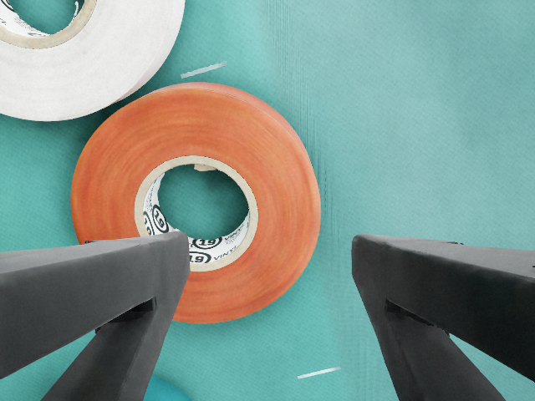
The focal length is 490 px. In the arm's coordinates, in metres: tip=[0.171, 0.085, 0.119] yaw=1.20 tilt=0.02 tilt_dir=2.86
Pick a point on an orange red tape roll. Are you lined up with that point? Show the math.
Orange red tape roll: at (277, 166)
Going straight down, the gripper lands at: (270, 218)
Error right in the image ~ 0.002 m
Error up in the image ~ 0.016 m
Image right, in the arm's axes = (cos(yaw), sin(yaw)) = (cos(1.20), sin(1.20)) = (0.362, 0.932)
Image up, in the arm's axes = (-sin(yaw), cos(yaw)) = (-0.932, 0.362)
Move = error right * image right + error up * image up = 0.002 * (0.362, 0.932) + 0.016 * (-0.932, 0.362) = (-0.014, 0.008) m
Target = tip + move = (0.171, 0.085) + (-0.014, 0.008) = (0.157, 0.093) m
Length of the move = sqrt((-0.014)**2 + 0.008**2) = 0.016 m
Lined up (within 0.02 m)? 0.016 < 0.02, so yes
